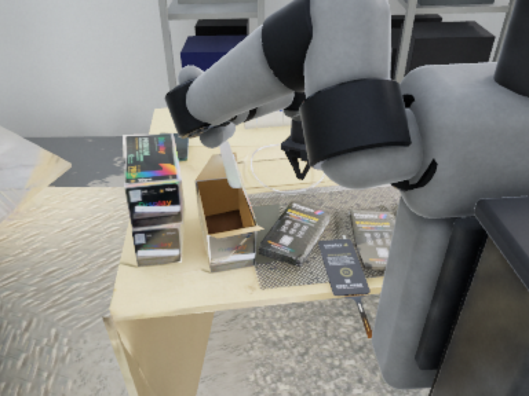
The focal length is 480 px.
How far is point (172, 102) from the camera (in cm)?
63.7
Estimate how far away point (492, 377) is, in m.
0.42
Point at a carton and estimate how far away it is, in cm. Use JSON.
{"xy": [154, 165], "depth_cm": 92.0}
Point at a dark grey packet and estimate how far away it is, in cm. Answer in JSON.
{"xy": [294, 244], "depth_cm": 98.8}
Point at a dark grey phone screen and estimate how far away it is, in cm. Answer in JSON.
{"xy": [358, 300], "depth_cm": 89.3}
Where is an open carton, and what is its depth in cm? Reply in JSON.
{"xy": [233, 216], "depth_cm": 111.3}
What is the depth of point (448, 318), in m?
0.51
